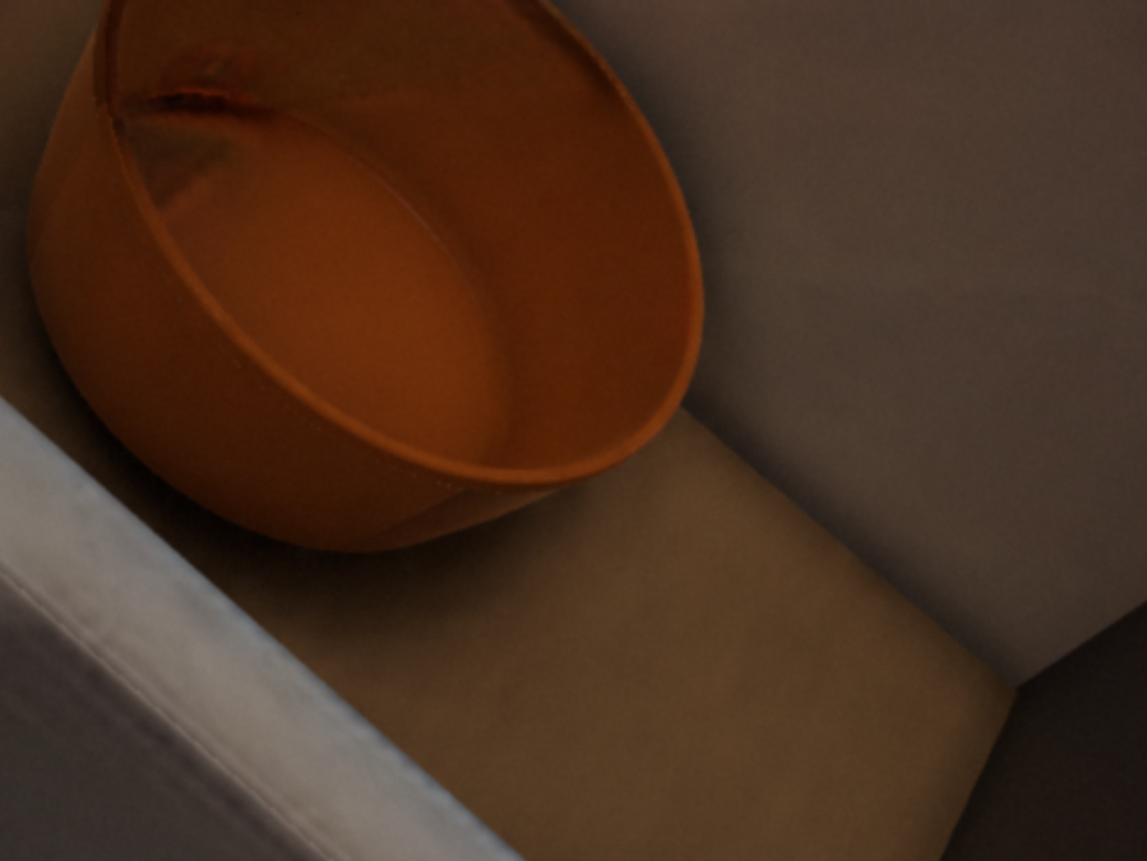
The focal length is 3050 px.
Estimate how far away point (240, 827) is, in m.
0.226
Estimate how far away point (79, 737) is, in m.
0.227
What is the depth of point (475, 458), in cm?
36.3
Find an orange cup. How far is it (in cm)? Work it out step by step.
Location: (270, 196)
Endpoints: (29, 276), (701, 276)
Span in pixels = 701 − 29 = 672 px
Actual span ≈ 7.9 cm
Depth = focal length × actual span ÷ span in pixels = 3050 × 7.9 ÷ 672 = 35.9 cm
